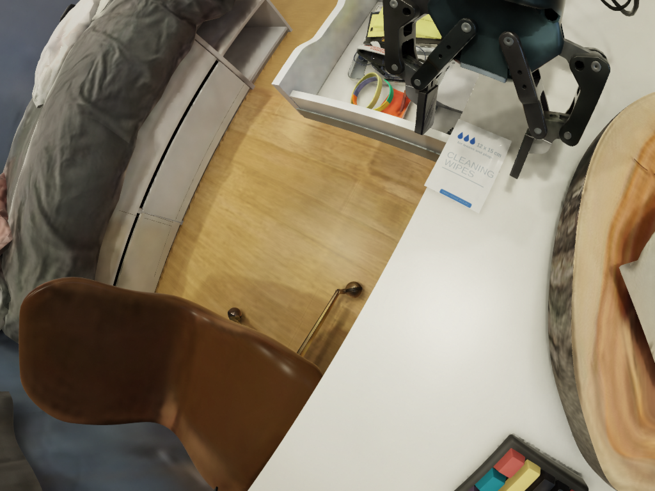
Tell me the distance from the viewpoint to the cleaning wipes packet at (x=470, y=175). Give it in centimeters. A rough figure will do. 24 cm
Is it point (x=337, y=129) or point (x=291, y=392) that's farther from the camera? point (x=337, y=129)
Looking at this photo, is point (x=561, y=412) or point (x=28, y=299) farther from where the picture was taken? point (x=28, y=299)
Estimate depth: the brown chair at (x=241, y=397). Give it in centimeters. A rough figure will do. 58 cm
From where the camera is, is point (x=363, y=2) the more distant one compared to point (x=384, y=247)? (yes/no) no
